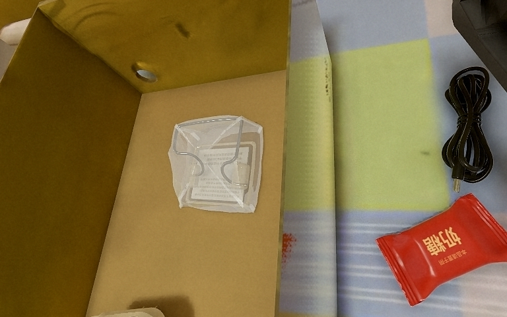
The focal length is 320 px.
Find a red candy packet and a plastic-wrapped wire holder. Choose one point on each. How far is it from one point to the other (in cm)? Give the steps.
Red candy packet: at (438, 247), depth ≈ 18.6 cm
Plastic-wrapped wire holder: at (225, 164), depth ≈ 24.3 cm
Difference in the image plane ≈ 13.9 cm
Depth difference = 24.3 − 18.6 = 5.7 cm
Straight-line distance = √(difference in the image plane² + depth difference²) = √(13.9² + 5.7²) = 15.0 cm
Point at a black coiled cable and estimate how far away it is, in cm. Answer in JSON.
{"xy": [458, 100], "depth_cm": 22.4}
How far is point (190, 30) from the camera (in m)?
0.26
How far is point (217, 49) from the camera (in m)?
0.28
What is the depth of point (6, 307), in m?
0.21
